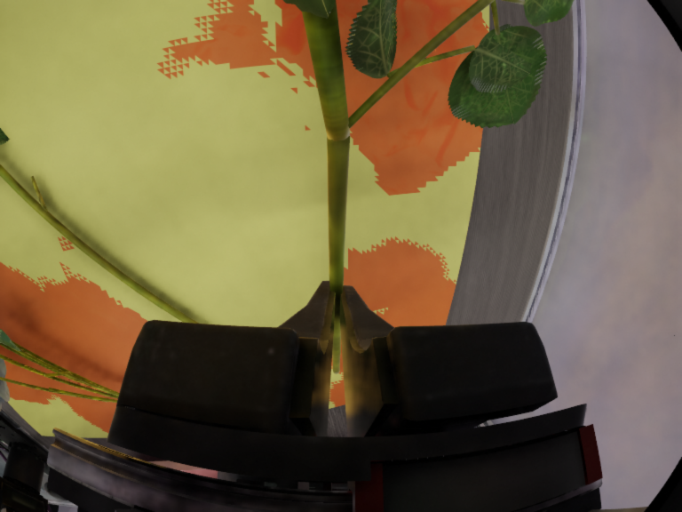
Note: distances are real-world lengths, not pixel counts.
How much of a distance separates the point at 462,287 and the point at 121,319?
30.0 cm

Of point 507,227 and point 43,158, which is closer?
point 43,158

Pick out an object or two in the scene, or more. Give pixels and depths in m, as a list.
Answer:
- rose stem (152, 296): 0.185 m

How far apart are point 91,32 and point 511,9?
10.93 inches

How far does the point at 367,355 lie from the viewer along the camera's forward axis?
44mm

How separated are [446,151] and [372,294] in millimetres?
125

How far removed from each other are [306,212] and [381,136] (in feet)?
0.224

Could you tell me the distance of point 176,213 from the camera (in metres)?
0.172

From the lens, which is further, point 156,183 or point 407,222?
point 407,222

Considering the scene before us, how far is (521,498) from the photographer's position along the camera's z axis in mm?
22

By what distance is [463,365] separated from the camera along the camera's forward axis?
0.107ft

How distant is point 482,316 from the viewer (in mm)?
327

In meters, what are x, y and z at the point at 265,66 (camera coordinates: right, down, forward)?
(-0.041, -0.103, 0.146)

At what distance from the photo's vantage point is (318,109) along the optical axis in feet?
0.549

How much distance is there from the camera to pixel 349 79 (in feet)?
0.533

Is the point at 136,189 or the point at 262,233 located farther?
the point at 262,233

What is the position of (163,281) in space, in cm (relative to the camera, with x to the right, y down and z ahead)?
(-12.1, 1.7, 19.1)

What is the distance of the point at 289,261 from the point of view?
21.4 cm
